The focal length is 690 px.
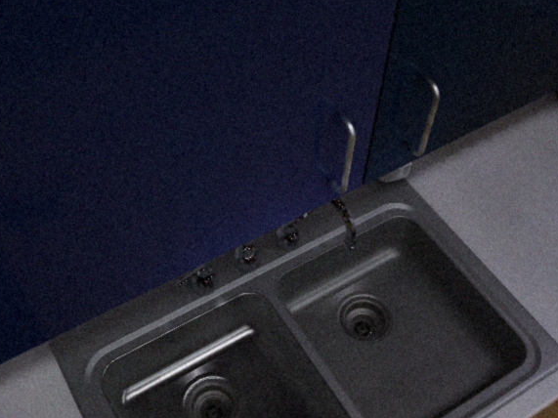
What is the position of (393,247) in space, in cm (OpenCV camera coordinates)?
(26.4, 9.0, 157.9)

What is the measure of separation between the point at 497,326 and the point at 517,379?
0.131 m

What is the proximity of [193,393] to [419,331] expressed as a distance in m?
0.497

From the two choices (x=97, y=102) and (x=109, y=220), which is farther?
(x=109, y=220)

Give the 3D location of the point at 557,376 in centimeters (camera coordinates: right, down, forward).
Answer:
(52.5, 31.6, 128.3)

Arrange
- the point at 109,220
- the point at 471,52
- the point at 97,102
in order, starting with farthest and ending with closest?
the point at 471,52
the point at 109,220
the point at 97,102

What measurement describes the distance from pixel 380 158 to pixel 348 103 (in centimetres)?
13.4

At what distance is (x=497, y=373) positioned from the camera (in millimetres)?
1408

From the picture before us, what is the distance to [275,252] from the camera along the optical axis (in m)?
1.430

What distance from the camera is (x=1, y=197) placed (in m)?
0.516

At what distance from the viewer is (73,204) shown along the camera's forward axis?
565 mm

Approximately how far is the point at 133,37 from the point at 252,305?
3.237 ft

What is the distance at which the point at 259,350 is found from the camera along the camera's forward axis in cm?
143.6

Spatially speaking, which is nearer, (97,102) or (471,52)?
(97,102)

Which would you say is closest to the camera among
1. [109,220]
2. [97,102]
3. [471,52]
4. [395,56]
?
[97,102]

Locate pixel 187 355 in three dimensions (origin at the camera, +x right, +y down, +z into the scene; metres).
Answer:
(-0.190, 0.302, 1.410)

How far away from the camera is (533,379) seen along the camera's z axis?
1274mm

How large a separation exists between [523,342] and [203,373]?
642 millimetres

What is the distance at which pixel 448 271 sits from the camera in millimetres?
1463

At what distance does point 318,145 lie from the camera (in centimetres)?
70.1

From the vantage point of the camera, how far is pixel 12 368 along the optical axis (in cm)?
126.8

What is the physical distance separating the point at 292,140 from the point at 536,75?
1.232 ft
